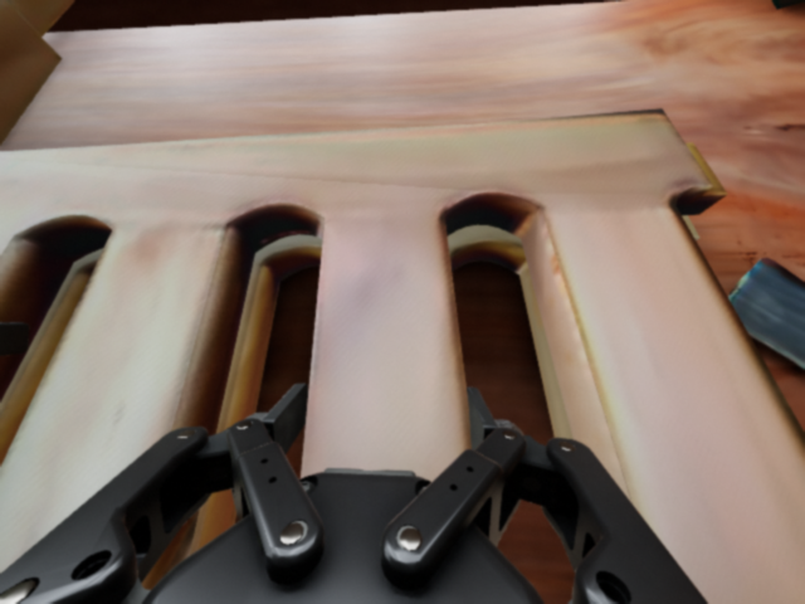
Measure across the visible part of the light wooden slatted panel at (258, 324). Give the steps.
Physical span ~ 14.3 cm
Opposite edges: (220, 413), (299, 234)
Span in pixels = sqrt((299 - 220)**2 + (413 - 234)**2) = 196 px
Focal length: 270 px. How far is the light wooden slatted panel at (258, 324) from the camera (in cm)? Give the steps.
Distance from the camera = focal length * physical span / span in pixels = 270 * 14.3 / 196 = 19.7 cm
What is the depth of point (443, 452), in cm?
12.7
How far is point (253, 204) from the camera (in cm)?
19.1
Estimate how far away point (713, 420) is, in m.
0.128
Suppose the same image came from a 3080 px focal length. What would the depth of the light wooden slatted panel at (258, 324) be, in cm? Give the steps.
Distance from the camera = focal length * physical span / span in pixels = 3080 * 14.3 / 196 = 224.7 cm
